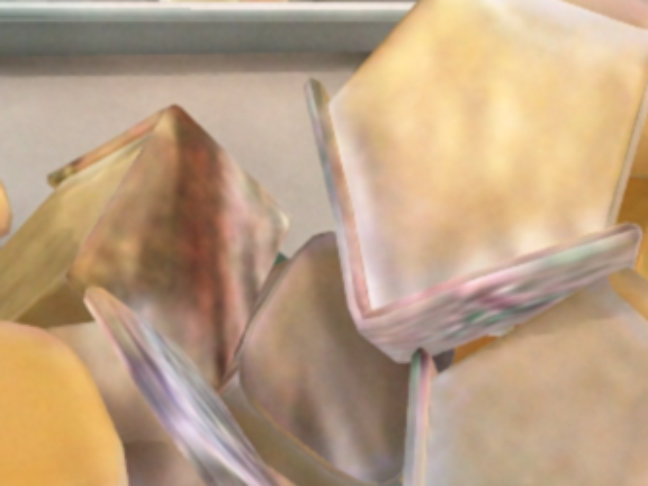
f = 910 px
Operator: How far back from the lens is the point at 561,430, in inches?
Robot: 6.6 in
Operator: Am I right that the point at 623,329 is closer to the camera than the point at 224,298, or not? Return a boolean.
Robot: true
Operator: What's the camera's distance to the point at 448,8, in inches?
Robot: 7.1 in
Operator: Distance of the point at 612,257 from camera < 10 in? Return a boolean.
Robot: true
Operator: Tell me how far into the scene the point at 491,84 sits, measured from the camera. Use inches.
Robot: 6.9 in
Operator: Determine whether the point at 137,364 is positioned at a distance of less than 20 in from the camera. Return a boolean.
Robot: true
